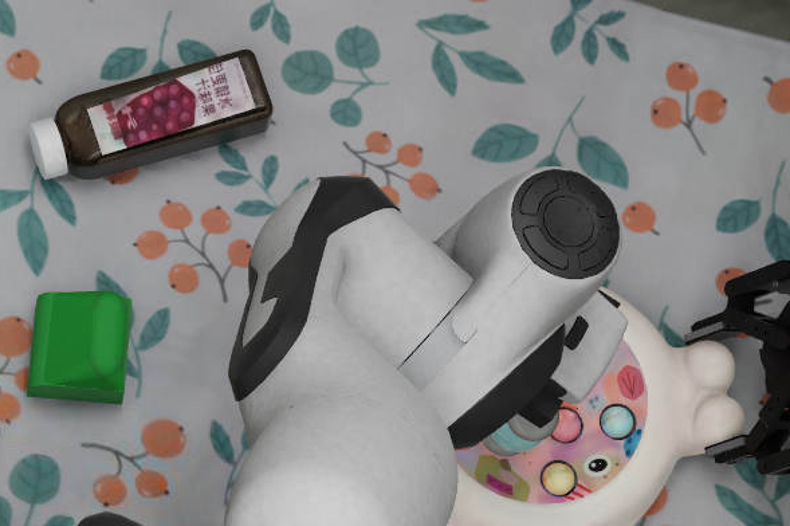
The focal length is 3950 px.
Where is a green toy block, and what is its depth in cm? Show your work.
Pixel: (79, 338)
Opposite edges: (74, 401), (84, 291)
Span in the image = √((84 − 74)² + (401 − 291)²) = 110 px
Real span ≈ 7.9 cm
Depth = focal length × real span ÷ span in the image = 3950 × 7.9 ÷ 110 = 283.7 cm
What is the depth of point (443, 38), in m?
2.798
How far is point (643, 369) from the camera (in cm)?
269.3
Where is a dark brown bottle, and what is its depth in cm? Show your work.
Pixel: (172, 95)
Opposite edges: (63, 144), (266, 87)
Span in the image = √((266 − 63)² + (144 − 87)²) = 211 px
Real span ≈ 14.6 cm
Depth = focal length × real span ÷ span in the image = 3950 × 14.6 ÷ 211 = 273.3 cm
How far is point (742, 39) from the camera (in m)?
2.823
